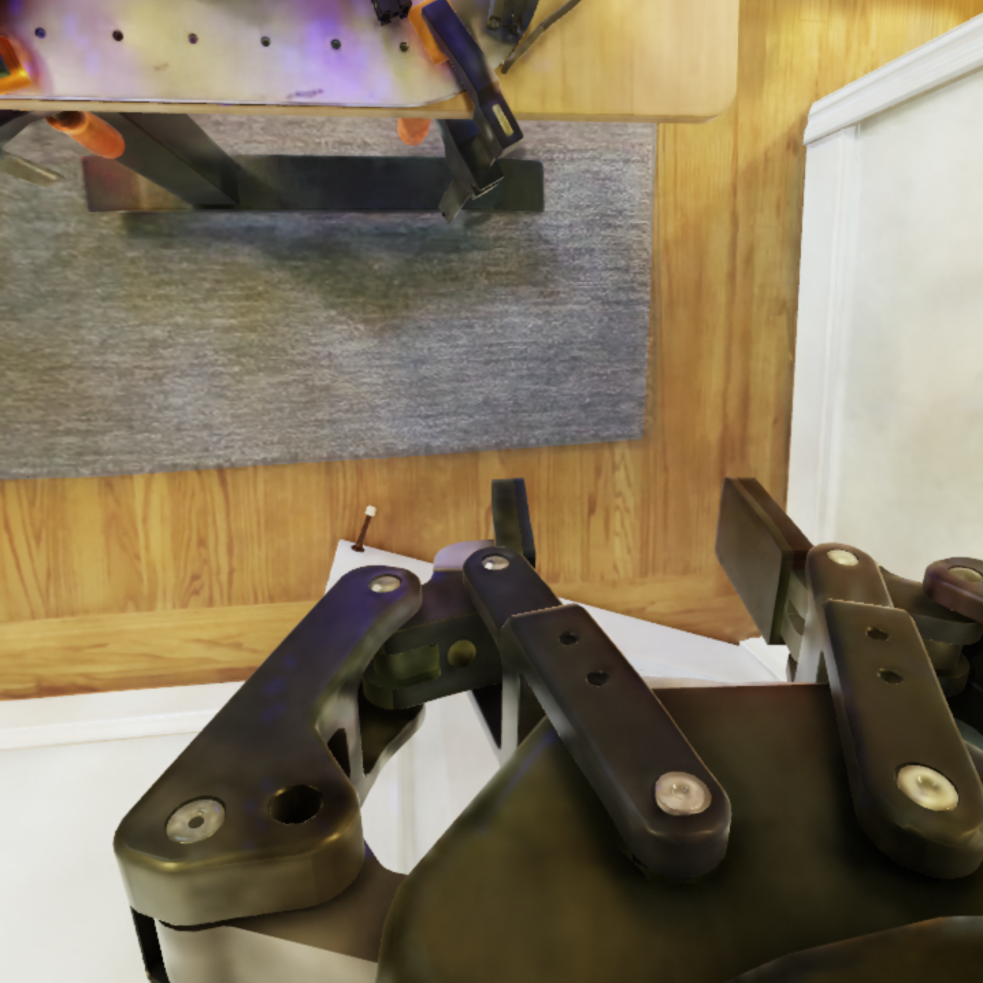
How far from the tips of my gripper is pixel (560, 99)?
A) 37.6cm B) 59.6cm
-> A
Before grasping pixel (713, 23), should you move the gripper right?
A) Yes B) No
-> A
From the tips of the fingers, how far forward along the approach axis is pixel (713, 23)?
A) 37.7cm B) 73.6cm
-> A
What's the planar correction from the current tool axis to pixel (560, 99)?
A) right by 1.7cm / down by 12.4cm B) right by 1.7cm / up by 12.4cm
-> B
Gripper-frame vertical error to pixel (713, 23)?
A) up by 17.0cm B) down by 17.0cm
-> A
